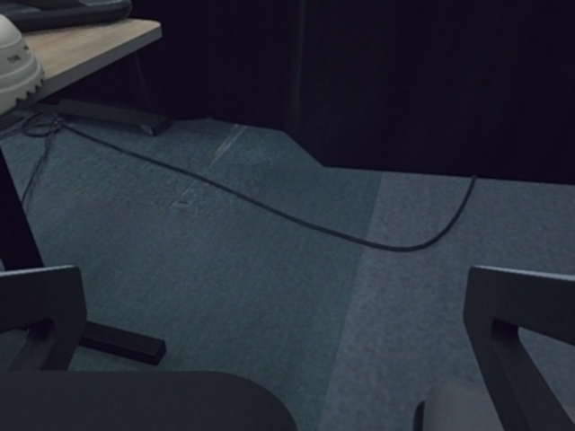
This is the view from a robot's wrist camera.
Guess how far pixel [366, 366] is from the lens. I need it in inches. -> 37.6 inches
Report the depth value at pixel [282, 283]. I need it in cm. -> 114.9 centimeters
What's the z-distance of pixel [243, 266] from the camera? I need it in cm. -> 119.7 centimeters
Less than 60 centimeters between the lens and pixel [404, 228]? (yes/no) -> No
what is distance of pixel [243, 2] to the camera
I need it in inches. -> 62.7 inches
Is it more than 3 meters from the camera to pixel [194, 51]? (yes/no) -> No
